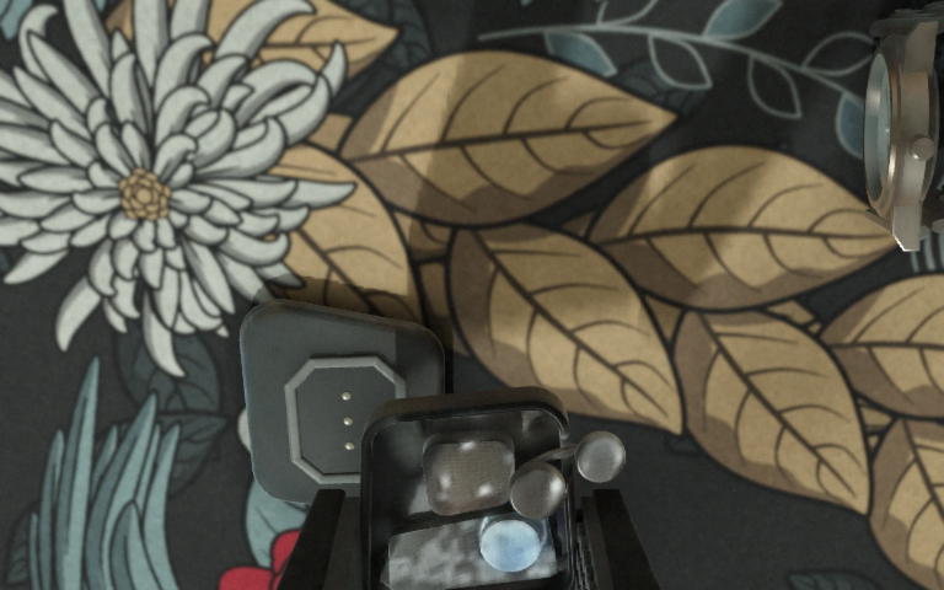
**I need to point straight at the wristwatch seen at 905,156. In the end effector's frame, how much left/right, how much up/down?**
The gripper should go 6.7 cm right and 6.3 cm up.

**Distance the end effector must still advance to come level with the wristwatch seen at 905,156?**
Around 1.0 cm to go.

